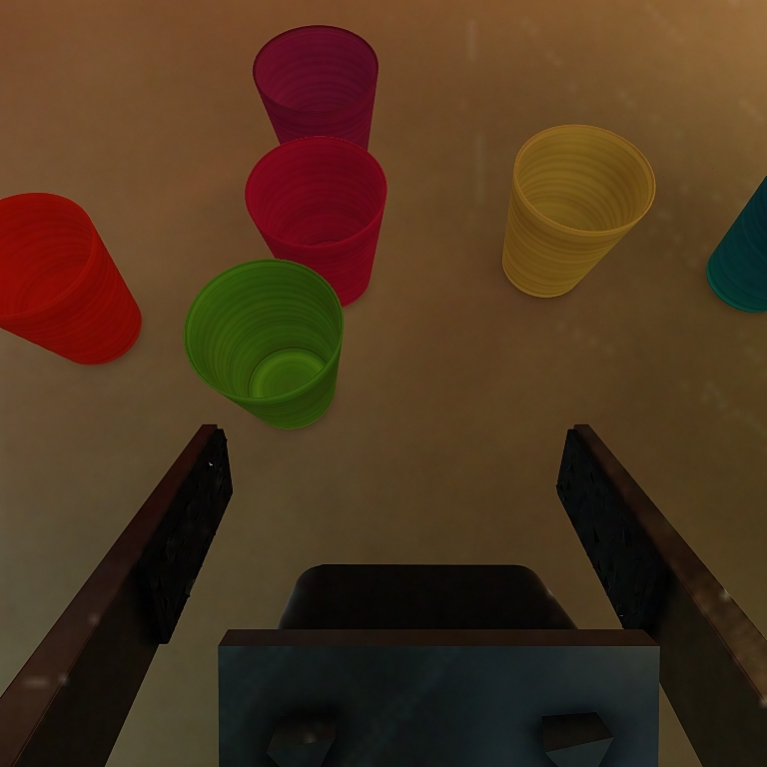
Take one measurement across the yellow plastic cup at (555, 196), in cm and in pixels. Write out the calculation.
Physical size ≈ 7.3 cm
Opposite edges: (516, 157), (609, 250)
Size in the image = √((609 - 516)² + (250 - 157)²) = 132 px
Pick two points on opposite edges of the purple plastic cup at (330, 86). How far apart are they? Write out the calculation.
Physical size ≈ 7.4 cm
Opposite edges: (254, 81), (375, 89)
Size in the image = √((375 - 254)² + (89 - 81)²) = 121 px
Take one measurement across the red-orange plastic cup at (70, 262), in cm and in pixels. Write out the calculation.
Physical size ≈ 9.1 cm
Opposite edges: (70, 199), (70, 360)
Size in the image = 360 - 199 = 161 px
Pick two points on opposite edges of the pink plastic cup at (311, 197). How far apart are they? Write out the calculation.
Physical size ≈ 7.9 cm
Opposite edges: (259, 159), (376, 245)
Size in the image = √((376 - 259)² + (245 - 159)²) = 145 px
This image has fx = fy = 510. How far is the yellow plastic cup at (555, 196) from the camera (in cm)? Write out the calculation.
Depth = focal length × physical size / size in the image = 510 × 7.3 / 132 = 28.2 cm
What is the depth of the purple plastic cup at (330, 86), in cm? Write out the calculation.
Depth = focal length × physical size / size in the image = 510 × 7.4 / 121 = 31.2 cm
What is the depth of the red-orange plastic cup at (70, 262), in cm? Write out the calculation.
Depth = focal length × physical size / size in the image = 510 × 9.1 / 161 = 28.8 cm
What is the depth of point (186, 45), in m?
0.435
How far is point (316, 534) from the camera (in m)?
0.285
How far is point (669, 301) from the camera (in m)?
0.342
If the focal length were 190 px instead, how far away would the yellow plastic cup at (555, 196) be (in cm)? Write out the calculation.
Depth = focal length × physical size / size in the image = 190 × 7.3 / 132 = 10.5 cm
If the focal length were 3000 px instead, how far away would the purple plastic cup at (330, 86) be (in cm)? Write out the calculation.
Depth = focal length × physical size / size in the image = 3000 × 7.4 / 121 = 183.5 cm
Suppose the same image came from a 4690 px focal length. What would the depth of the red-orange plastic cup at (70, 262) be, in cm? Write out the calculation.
Depth = focal length × physical size / size in the image = 4690 × 9.1 / 161 = 265.1 cm
